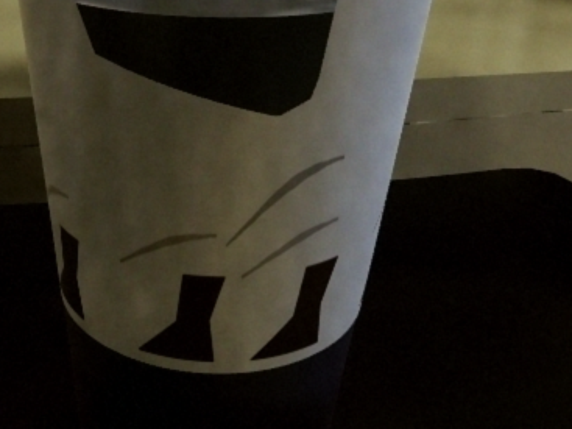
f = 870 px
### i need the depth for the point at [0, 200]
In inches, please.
Around 9.5 inches.

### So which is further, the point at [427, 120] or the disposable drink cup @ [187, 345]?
The point at [427, 120] is the farther one.

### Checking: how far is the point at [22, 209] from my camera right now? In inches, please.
Estimated at 13.9 inches.

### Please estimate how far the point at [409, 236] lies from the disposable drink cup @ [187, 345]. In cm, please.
That's roughly 19.5 centimetres.

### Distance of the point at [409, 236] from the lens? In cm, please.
Close to 35.1 centimetres.

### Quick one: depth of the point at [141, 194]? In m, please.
Somewhere near 0.153 metres.

